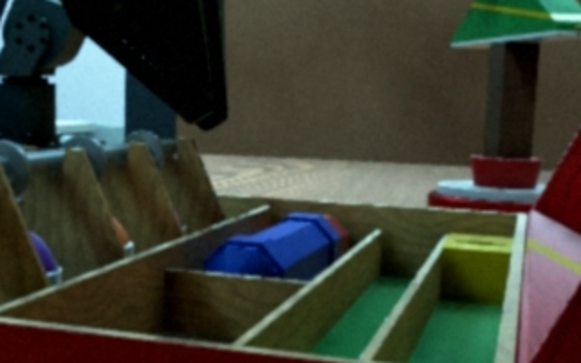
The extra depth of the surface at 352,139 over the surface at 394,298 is 105 cm.
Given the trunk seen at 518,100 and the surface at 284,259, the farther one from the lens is the trunk seen at 518,100.
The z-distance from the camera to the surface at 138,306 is 32 cm.
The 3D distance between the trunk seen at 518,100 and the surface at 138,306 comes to 47 cm.
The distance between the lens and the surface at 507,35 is 72 cm.
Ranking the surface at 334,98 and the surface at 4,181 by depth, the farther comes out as the surface at 334,98.
